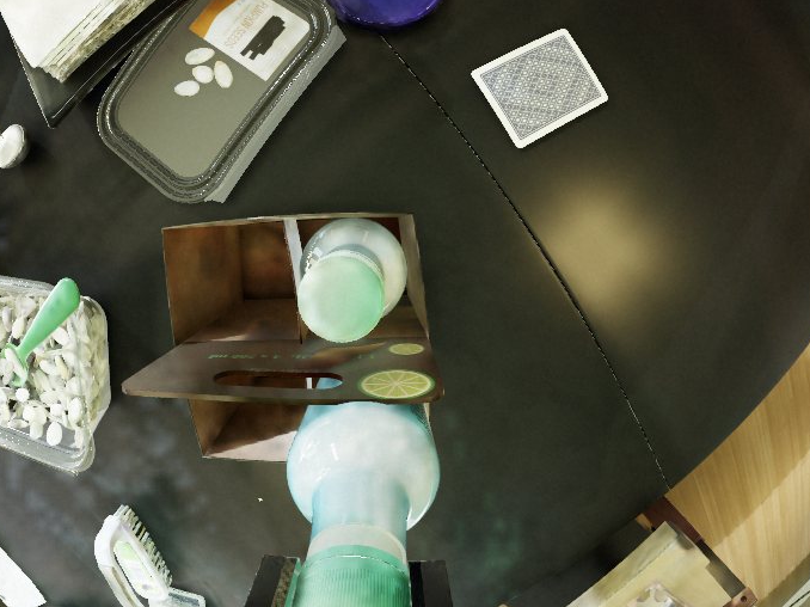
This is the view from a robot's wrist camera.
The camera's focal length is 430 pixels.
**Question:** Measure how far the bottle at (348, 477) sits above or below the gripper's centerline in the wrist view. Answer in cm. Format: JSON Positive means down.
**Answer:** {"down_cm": -1.3}

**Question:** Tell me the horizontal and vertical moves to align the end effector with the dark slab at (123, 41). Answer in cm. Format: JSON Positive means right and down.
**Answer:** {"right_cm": -17.1, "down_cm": -21.1}

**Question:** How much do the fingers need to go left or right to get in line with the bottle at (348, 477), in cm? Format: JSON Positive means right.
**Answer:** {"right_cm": -0.3}

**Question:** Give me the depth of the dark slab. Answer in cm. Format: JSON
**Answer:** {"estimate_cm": 21.5}

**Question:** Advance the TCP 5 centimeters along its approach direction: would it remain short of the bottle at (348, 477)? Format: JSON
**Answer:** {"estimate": false}

